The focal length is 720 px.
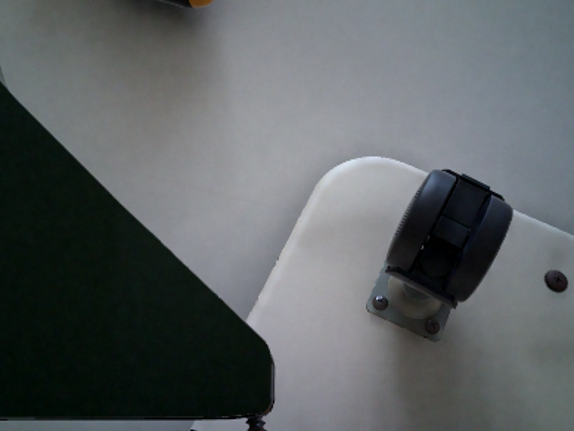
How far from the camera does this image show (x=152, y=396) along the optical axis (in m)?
0.120

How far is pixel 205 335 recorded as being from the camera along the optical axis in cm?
12.5

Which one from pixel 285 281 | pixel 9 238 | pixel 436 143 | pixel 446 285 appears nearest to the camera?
pixel 9 238

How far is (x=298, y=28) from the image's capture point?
15.04 inches

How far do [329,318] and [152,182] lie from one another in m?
0.122

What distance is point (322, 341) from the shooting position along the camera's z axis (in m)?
0.290

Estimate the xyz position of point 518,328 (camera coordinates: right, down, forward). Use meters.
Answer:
(0.097, 0.047, 0.301)

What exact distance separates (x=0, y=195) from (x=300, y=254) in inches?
7.75

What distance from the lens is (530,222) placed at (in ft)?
1.070

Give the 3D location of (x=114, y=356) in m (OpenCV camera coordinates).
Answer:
(-0.029, 0.023, 0.121)

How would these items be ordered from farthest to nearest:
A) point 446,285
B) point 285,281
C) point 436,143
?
point 436,143
point 285,281
point 446,285

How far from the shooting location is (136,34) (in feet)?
1.255

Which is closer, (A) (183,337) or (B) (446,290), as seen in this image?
(A) (183,337)

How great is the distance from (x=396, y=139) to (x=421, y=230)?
0.383ft

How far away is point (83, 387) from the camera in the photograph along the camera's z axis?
11.8cm

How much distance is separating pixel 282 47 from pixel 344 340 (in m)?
0.166

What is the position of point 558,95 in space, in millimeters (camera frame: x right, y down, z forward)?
(141, -62, 370)

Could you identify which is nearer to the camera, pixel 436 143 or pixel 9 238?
pixel 9 238

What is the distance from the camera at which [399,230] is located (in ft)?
0.860

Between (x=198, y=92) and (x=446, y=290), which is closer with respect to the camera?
(x=446, y=290)

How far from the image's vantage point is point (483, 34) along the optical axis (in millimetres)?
379

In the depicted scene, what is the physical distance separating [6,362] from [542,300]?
248mm
